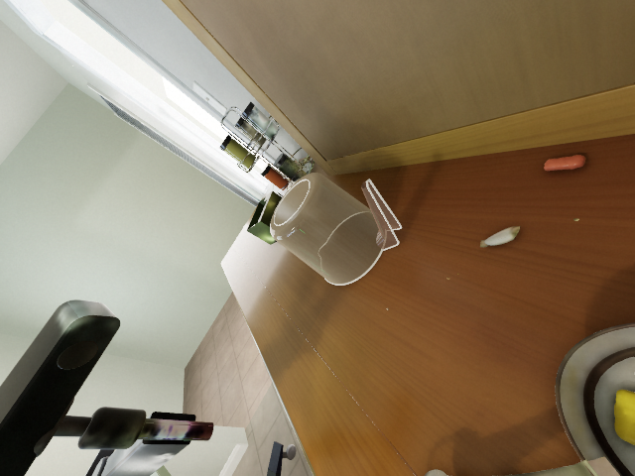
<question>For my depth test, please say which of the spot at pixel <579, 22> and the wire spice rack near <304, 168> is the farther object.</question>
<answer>wire spice rack near <304, 168></answer>
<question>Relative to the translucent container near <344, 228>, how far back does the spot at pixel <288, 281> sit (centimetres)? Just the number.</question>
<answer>17.0</answer>
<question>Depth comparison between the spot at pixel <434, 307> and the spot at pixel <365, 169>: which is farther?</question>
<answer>spot at pixel <365, 169></answer>
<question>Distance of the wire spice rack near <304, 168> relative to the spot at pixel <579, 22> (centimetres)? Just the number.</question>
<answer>60.8</answer>
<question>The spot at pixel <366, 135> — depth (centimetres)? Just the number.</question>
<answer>34.6</answer>
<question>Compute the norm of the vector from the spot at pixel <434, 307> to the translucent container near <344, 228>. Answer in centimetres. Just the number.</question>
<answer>12.4</answer>
